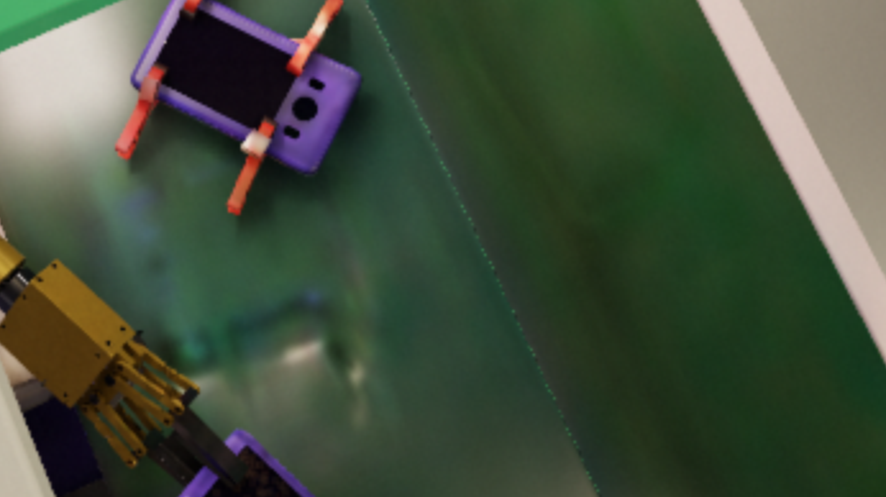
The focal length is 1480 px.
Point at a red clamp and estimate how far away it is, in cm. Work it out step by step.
Pixel: (152, 85)
Edge pixels: (123, 156), (161, 64)
Size in pixels = sqrt((161 - 123)^2 + (156 - 64)^2) = 100 px
Physical size: about 9.5 cm
Depth = focal length * physical size / size in pixels = 1480 * 9.5 / 100 = 140.6 cm
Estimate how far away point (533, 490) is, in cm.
137.3
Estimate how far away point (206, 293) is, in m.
1.413
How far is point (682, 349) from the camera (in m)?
1.397
